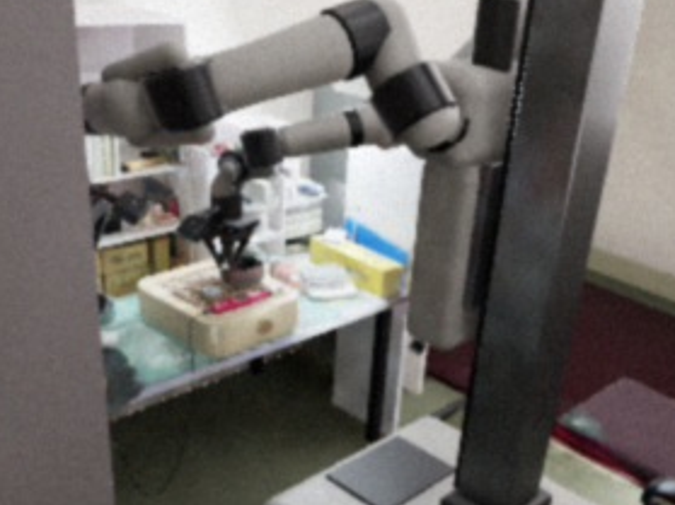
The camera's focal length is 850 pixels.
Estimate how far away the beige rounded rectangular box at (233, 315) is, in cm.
149.8
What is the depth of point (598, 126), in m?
1.102
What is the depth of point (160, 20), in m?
1.499
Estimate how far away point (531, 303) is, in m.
1.195
